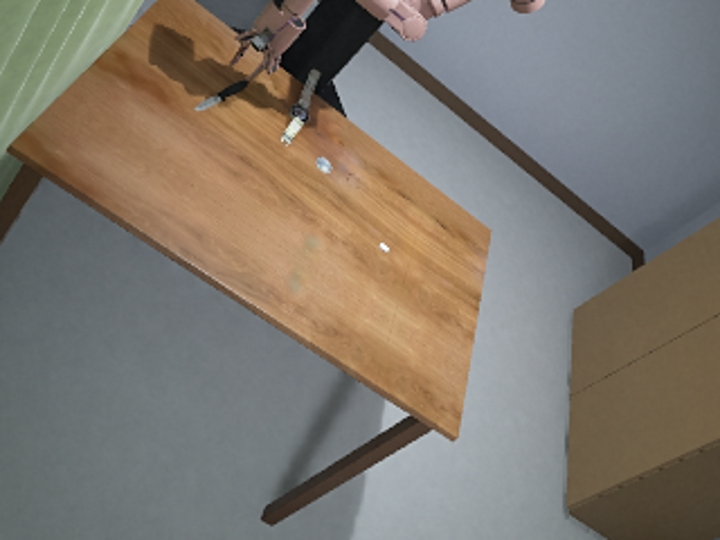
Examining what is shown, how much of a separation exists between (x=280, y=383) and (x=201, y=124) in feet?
3.249

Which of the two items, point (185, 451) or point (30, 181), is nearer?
point (30, 181)

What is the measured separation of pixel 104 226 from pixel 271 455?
2.684 ft

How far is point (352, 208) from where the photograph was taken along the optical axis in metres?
1.913

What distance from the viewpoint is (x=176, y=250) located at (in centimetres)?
154.4

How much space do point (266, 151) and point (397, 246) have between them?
15.17 inches

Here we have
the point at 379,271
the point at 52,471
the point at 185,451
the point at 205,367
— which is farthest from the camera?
the point at 205,367

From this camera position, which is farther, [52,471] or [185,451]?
[185,451]

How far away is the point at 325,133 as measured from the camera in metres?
1.996

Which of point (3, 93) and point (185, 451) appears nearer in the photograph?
point (3, 93)

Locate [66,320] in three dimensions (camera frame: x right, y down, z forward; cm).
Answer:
(-76.1, 12.7, 218.2)

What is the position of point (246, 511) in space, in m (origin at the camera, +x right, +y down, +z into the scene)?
(-0.296, 0.637, 2.213)

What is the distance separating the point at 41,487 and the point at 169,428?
350mm

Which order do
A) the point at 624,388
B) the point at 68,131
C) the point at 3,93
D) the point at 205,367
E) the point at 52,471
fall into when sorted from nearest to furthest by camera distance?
the point at 3,93
the point at 68,131
the point at 52,471
the point at 205,367
the point at 624,388

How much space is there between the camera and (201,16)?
6.355 feet

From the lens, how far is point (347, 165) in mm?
1986

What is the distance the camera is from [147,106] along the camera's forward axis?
1.684 metres

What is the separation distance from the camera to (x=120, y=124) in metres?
1.617

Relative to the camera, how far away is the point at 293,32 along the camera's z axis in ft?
5.487

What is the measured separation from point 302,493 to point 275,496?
0.225m

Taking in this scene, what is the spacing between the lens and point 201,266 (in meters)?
1.560

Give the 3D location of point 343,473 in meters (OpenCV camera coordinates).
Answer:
(-0.037, 0.488, 1.984)

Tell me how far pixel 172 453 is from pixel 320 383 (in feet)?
1.825
